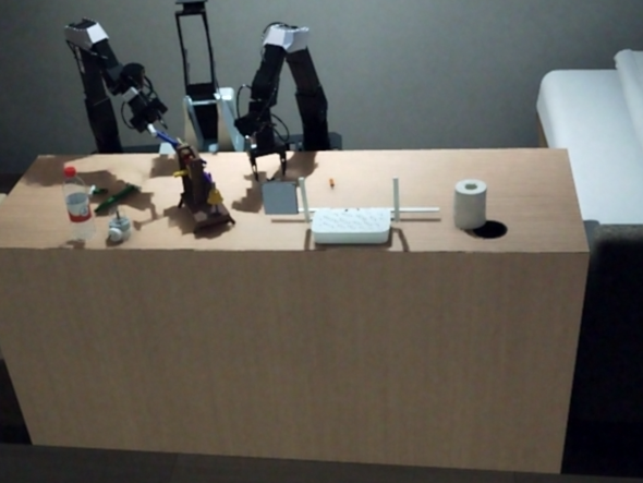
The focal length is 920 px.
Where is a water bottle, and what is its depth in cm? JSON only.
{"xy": [74, 200], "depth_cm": 240.5}
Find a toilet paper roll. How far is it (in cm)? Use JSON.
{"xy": [466, 204], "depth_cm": 230.0}
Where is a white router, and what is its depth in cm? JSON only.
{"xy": [366, 226], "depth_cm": 232.8}
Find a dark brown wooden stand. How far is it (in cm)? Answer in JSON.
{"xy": [197, 196], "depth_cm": 249.1}
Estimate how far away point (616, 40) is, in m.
3.564
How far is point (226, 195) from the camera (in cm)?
261.6
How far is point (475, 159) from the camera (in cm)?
263.2
